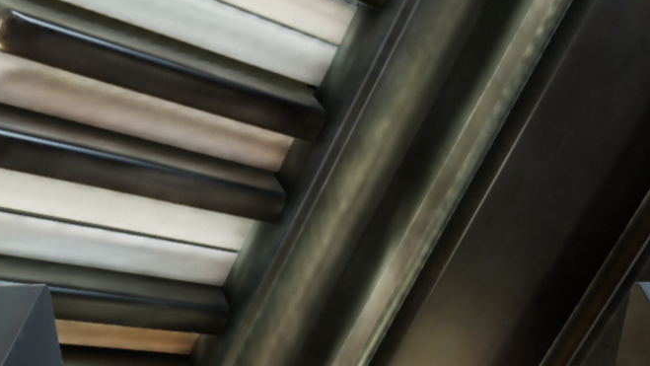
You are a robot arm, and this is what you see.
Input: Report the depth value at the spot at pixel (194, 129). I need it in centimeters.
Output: 22.9 cm
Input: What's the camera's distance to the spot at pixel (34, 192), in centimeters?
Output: 21.6 cm
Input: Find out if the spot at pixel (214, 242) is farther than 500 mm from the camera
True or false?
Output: False
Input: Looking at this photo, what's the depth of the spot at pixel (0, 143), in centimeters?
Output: 19.3 cm
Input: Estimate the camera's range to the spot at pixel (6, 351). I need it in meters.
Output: 0.104 m
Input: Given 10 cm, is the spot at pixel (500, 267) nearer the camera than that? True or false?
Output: False
